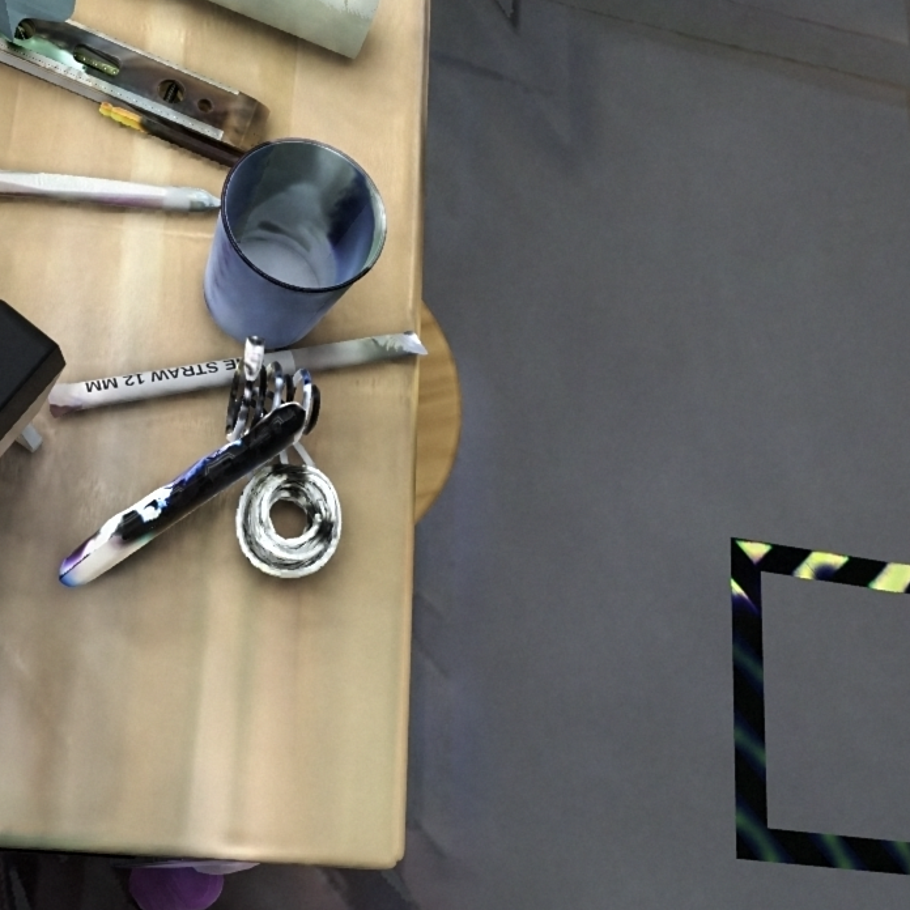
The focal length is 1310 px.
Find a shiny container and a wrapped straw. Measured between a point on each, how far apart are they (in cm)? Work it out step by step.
Shiny container: pixel (289, 205), depth ~ 83.2 cm
Wrapped straw: pixel (123, 390), depth ~ 80.3 cm
Gap across the image ~ 15.6 cm
Depth gap = 83.2 - 80.3 = 2.9 cm
Distance = sqrt(gap across the image**2 + depth gap**2) = sqrt(15.6**2 + 2.9**2) = 15.9 cm
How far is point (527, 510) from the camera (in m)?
1.971
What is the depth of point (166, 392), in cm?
81.4
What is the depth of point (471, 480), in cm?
195.9
